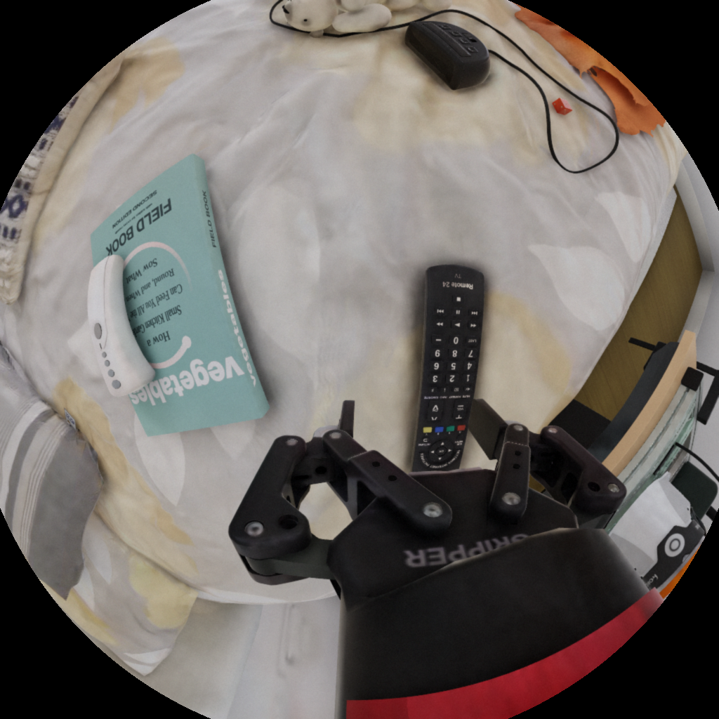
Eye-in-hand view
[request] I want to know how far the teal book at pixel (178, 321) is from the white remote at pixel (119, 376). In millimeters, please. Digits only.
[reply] 79
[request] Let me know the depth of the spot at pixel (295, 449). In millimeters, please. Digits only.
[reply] 101
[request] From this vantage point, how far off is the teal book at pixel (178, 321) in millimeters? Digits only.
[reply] 188
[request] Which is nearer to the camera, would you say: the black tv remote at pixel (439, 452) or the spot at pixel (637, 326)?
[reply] black tv remote at pixel (439, 452)
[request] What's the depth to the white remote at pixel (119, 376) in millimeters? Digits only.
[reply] 170
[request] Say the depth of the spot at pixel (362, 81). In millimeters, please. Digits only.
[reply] 151
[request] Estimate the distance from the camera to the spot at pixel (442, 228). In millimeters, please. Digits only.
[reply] 196
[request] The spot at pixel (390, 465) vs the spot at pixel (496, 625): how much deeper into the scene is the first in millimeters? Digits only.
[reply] 65
